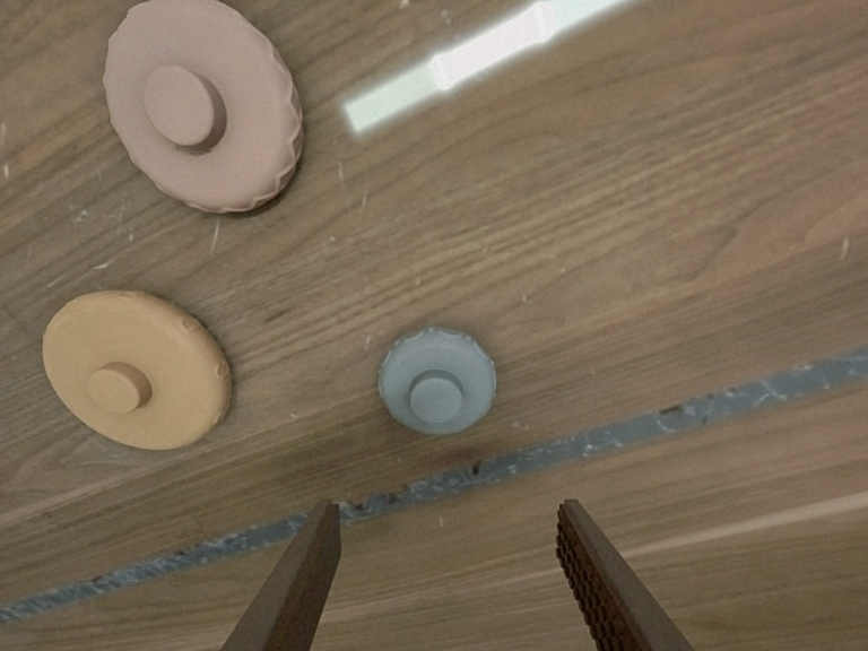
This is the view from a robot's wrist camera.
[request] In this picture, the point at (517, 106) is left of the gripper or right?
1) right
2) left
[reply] 1) right
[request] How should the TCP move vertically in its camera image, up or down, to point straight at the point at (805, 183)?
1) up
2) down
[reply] 1) up
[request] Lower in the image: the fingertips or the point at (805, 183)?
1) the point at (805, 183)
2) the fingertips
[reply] 2) the fingertips
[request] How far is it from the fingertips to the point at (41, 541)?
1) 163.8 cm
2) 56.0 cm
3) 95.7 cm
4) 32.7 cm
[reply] 4) 32.7 cm
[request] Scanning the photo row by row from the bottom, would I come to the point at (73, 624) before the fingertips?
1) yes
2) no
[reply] 1) yes
